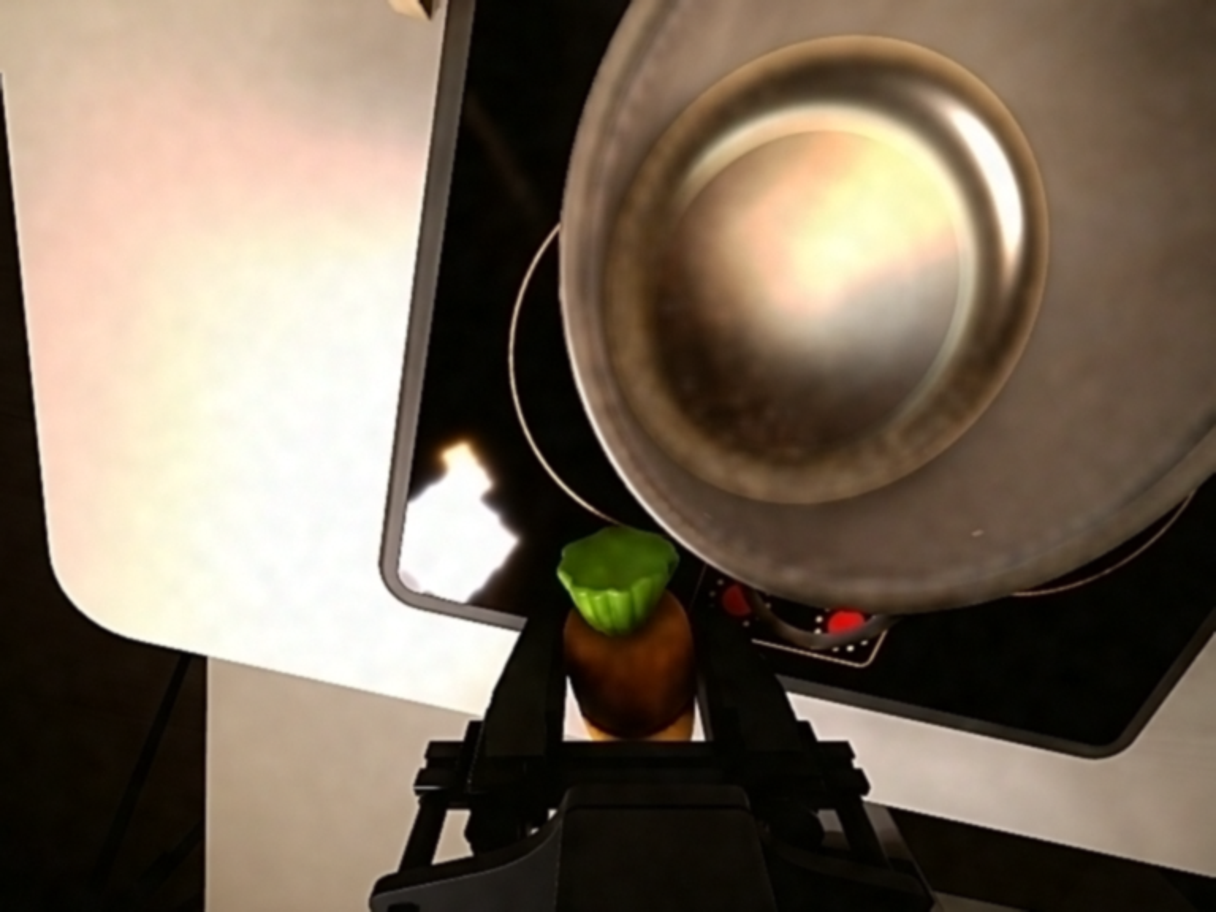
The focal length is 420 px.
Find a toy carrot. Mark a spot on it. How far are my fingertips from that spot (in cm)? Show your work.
Where the fingertips would meet: pixel (630, 635), depth ≈ 13.5 cm
Toy carrot: pixel (623, 586), depth ≈ 10.0 cm
Forward = object depth - fingertip depth = 10.0 - 13.5 = -3.5 cm
Right of the fingertips ≈ -0.4 cm
Down from the fingertips ≈ -2.6 cm
Distance = √(forward² + right² + down²) = √((-3.5)² + (-0.4)² + (-2.6)²) = 4.4 cm
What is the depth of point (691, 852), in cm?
5.7
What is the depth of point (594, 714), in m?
0.112
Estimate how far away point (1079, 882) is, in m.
0.947
